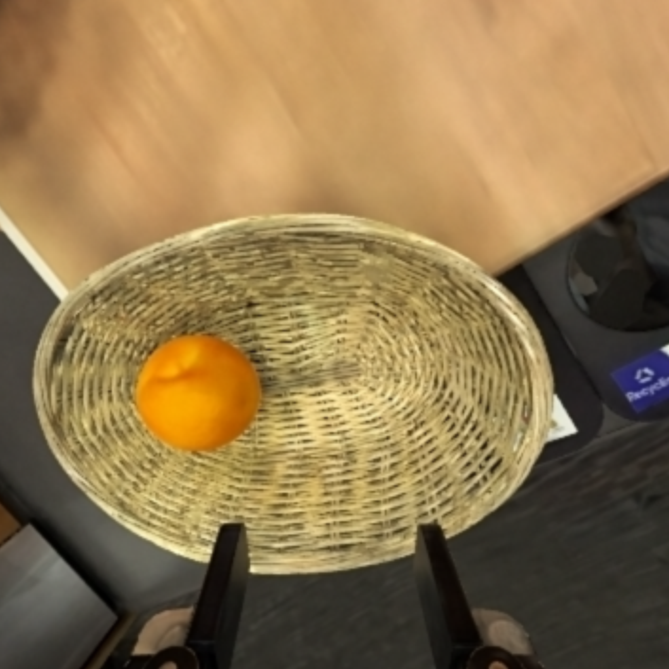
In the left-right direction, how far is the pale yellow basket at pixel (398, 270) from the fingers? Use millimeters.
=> Right: 26 mm.
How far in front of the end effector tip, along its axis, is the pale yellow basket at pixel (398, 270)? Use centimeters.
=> About 6 cm.
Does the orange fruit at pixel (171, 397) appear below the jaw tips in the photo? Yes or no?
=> No.
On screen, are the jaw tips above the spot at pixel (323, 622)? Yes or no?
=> Yes.
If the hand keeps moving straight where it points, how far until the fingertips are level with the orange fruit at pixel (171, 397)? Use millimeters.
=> About 59 mm.
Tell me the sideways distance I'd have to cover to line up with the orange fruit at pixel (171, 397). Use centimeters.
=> Left: 7 cm.
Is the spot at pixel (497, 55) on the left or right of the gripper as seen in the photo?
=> Right.
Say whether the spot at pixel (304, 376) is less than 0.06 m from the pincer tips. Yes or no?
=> No.
